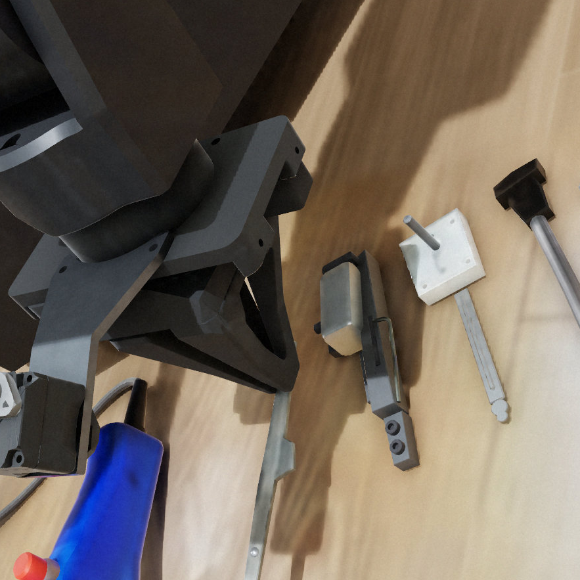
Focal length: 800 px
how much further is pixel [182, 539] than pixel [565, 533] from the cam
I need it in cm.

Around 11.2 centimetres.

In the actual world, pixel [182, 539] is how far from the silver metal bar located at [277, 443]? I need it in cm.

Around 8.9 centimetres.

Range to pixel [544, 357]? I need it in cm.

Around 29.9 centimetres.

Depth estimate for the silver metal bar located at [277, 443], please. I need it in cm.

Around 32.0 centimetres.

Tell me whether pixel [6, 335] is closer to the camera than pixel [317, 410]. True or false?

False.

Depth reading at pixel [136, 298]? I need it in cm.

Around 26.8 centimetres.

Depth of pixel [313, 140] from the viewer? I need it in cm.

Around 46.5 centimetres.

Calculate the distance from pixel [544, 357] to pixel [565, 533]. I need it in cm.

Around 6.7 centimetres.

